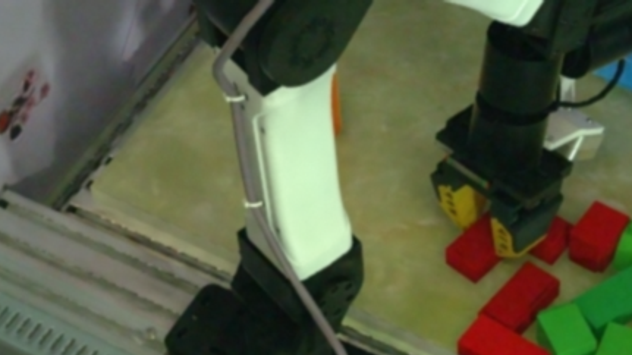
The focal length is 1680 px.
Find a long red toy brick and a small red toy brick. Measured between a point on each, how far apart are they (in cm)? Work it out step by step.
Long red toy brick: pixel (471, 242), depth ≈ 132.8 cm
Small red toy brick: pixel (588, 245), depth ≈ 131.1 cm
Difference in the image plane ≈ 9.0 cm
Depth difference = 132.8 - 131.1 = 1.7 cm
Straight-line distance = √(difference in the image plane² + depth difference²) = √(9.0² + 1.7²) = 9.2 cm
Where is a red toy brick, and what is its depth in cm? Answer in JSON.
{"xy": [505, 352], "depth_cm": 126.6}
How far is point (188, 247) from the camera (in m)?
1.40
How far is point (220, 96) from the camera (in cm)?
147.3
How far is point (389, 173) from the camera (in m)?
1.41
